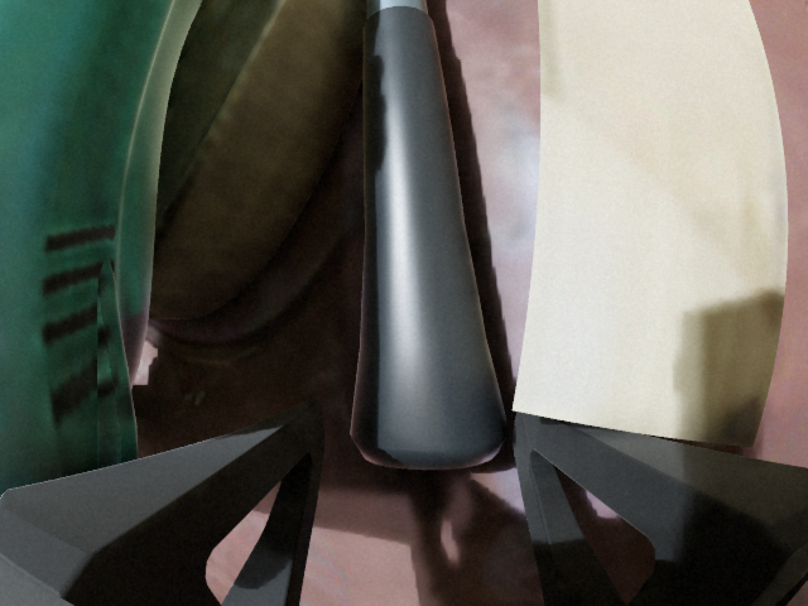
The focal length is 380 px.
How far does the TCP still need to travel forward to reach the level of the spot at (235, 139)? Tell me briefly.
About 20 millimeters.
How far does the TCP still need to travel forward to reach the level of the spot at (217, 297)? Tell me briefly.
About 47 millimeters.
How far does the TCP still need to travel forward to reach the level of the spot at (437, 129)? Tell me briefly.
About 22 millimeters.
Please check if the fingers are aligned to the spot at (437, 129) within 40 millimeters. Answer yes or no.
No
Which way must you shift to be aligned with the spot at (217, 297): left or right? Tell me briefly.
Going by the photo, left.
